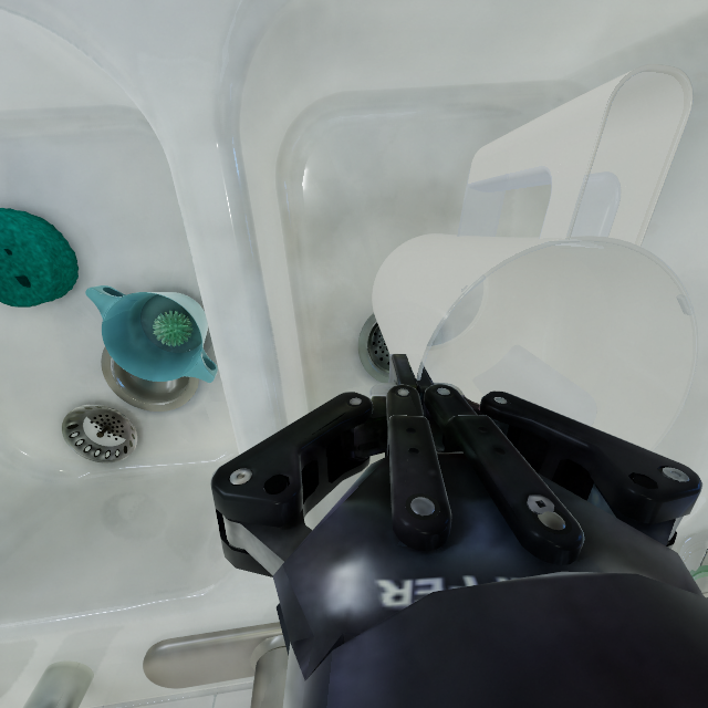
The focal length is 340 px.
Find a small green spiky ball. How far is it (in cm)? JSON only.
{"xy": [172, 331], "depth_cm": 37.0}
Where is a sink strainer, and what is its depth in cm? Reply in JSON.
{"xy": [74, 439], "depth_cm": 44.1}
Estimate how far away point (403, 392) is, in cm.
12.5
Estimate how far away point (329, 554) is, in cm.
6.9
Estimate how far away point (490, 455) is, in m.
0.088
